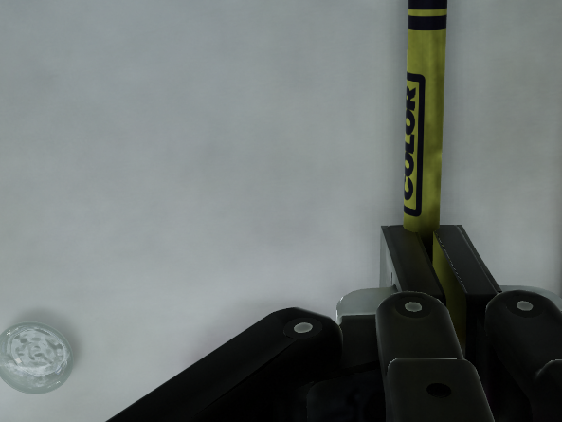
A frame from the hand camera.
horizontal and vertical fingertip correction for the small glass bead at x=32, y=358 - 4 inches to the left / 1 inch down
